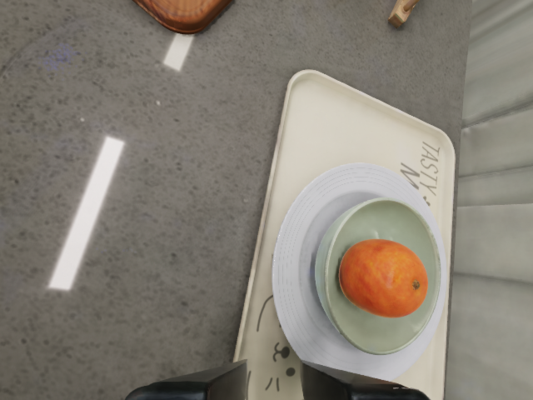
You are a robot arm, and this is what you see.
side shift to align with the orange (m; positive means right) = 0.097
side shift to align with the spot at <430, 142> (m; positive means right) = 0.238
side shift to align with the spot at <144, 271> (m; count right as positive) = -0.112
side shift to align with the spot at <135, 298> (m; use signs: + is right) = -0.118
remaining stroke from the jaw tips to the orange (m) = 0.053
